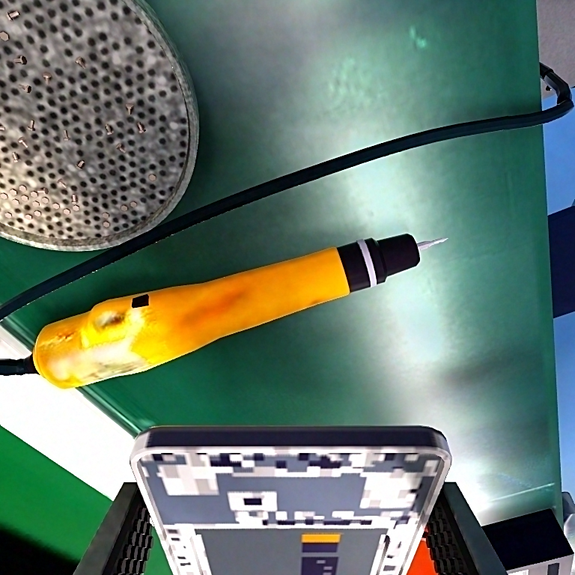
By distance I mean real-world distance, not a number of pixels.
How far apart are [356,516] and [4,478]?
43.1cm

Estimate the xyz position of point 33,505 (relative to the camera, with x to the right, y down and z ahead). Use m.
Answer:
(-0.259, 0.222, 0.471)

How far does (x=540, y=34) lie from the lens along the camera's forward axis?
2.080 feet

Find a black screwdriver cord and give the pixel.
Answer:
(262, 189)

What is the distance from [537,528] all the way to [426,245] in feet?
1.395

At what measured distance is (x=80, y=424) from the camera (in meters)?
0.320

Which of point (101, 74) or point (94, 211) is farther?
point (94, 211)

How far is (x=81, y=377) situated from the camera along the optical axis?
241 millimetres

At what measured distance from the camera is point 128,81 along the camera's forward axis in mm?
180

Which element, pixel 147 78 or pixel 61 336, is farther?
pixel 61 336

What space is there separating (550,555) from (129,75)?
56.8 cm

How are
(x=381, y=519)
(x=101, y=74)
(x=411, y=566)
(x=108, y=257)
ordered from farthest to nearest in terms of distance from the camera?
1. (x=411, y=566)
2. (x=108, y=257)
3. (x=101, y=74)
4. (x=381, y=519)

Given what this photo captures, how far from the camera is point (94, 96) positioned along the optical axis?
18.2cm

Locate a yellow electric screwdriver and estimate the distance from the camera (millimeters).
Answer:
(137, 325), 232 millimeters

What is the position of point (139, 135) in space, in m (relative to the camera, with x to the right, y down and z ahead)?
(-0.062, -0.063, 0.194)

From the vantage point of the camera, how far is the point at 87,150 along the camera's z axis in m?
0.196

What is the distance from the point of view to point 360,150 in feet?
0.629

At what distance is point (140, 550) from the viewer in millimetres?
123
